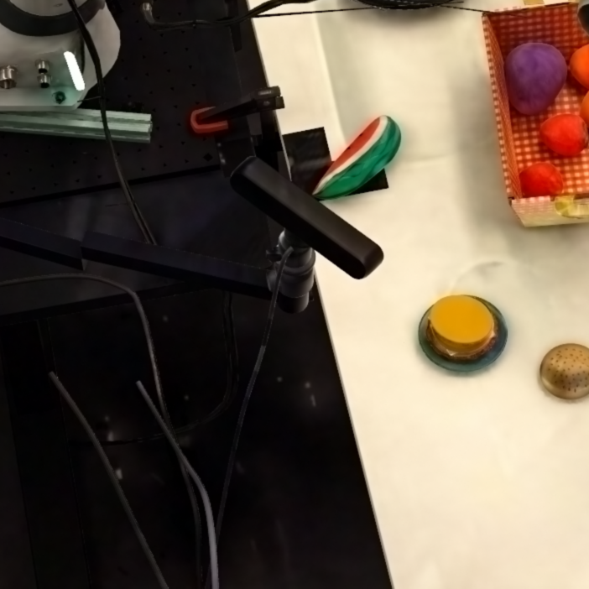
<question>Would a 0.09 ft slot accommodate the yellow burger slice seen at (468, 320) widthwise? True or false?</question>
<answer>False</answer>
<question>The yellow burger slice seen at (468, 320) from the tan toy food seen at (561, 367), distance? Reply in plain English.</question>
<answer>~0.4 ft</answer>
